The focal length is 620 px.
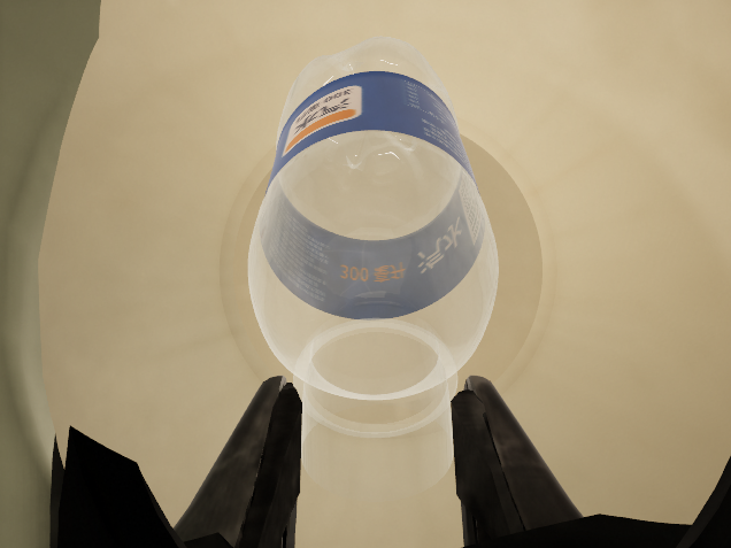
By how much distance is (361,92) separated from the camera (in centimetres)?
16.5

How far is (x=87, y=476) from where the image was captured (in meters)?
0.016

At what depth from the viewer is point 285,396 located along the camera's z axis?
0.103 m

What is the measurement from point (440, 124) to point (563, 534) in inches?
6.01

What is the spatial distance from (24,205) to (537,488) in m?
0.082

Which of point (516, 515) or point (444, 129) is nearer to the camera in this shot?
point (516, 515)

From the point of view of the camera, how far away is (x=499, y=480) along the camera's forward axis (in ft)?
0.280

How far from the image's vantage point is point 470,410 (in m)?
0.099

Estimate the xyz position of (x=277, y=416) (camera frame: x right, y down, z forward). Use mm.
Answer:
(-14, 22, 98)

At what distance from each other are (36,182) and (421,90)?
167mm

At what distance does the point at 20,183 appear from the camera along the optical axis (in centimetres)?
1.7

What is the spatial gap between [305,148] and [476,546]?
0.446 ft

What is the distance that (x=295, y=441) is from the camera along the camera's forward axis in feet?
0.315

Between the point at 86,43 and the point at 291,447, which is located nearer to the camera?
the point at 86,43

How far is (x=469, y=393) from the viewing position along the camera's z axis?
0.105m

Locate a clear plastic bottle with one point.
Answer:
[390, 156]

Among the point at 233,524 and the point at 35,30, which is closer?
the point at 35,30

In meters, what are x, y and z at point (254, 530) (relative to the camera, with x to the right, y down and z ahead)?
(-0.014, 0.032, 0.077)
